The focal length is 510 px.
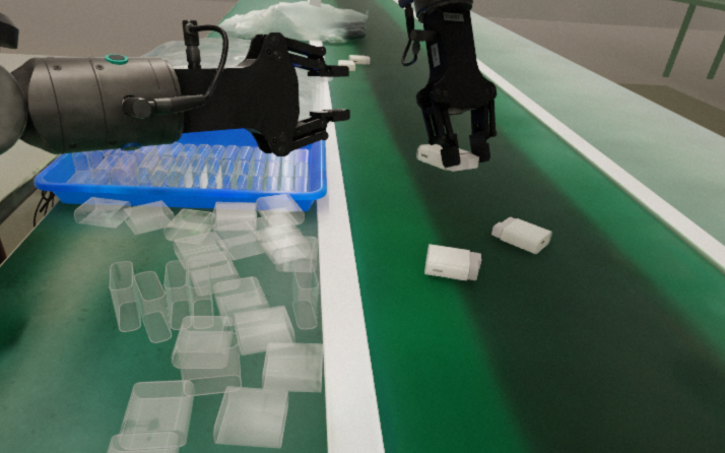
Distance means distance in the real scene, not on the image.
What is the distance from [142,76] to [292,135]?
0.408 ft

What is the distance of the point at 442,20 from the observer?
51.2 cm

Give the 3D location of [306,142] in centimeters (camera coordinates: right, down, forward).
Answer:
(-4.7, -6.8, 42.4)

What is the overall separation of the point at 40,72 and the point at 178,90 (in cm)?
7.7

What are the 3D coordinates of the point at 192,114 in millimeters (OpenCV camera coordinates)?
(-119, -78, 361)

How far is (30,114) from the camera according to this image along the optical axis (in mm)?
288

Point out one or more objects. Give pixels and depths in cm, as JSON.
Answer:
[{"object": "loose clear case", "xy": [151, 401], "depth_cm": 32.8}]

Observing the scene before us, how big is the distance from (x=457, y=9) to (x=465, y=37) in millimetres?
27

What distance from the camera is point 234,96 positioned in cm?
37.7

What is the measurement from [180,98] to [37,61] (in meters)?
0.082

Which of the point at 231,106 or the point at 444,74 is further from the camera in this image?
the point at 444,74

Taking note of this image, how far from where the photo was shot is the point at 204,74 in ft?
1.183

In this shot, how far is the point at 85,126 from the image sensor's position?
30.7cm

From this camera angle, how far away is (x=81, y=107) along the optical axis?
0.992 ft

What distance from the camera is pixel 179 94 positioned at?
336 millimetres

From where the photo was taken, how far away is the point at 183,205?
601 millimetres

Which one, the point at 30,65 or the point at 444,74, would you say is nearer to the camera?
the point at 30,65

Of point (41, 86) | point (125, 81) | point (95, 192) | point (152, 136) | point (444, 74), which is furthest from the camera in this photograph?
point (95, 192)
